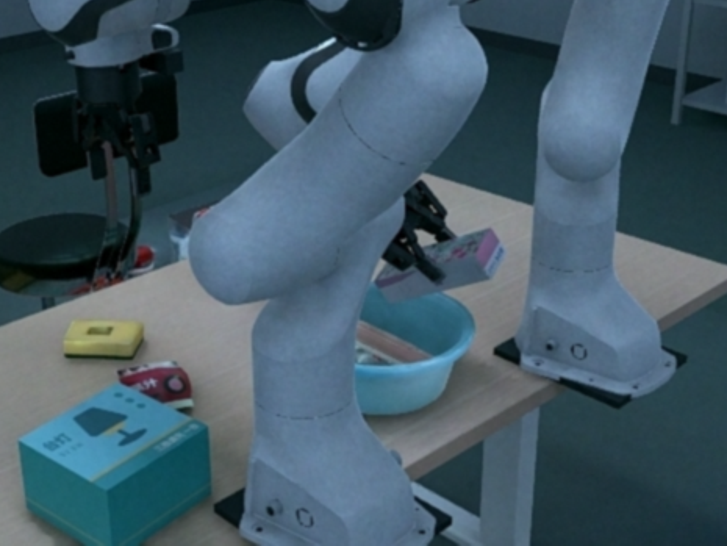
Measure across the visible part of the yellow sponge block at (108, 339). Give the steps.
Actual size ≈ 10.9 cm
Endpoints: (64, 339), (143, 339)
Size in the image = 143 − 64 = 79 px
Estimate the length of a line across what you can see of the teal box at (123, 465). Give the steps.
Actual size ≈ 20.4 cm
Endpoints: (37, 515), (200, 422)
Size in the image = √((200 − 37)² + (515 − 422)²) = 188 px
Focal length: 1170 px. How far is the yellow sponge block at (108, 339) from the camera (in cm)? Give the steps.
Distance = focal length × actual size / size in the image = 1170 × 10.9 / 79 = 161.4 cm
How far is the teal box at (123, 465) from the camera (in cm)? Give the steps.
Distance = focal length × actual size / size in the image = 1170 × 20.4 / 188 = 127.0 cm
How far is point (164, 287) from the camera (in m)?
1.833
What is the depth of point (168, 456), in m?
1.256
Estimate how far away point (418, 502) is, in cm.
130.0
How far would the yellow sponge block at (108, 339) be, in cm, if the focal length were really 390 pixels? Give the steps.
Distance = focal length × actual size / size in the image = 390 × 10.9 / 79 = 53.8 cm
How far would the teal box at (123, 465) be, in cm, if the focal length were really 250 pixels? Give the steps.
Distance = focal length × actual size / size in the image = 250 × 20.4 / 188 = 27.1 cm
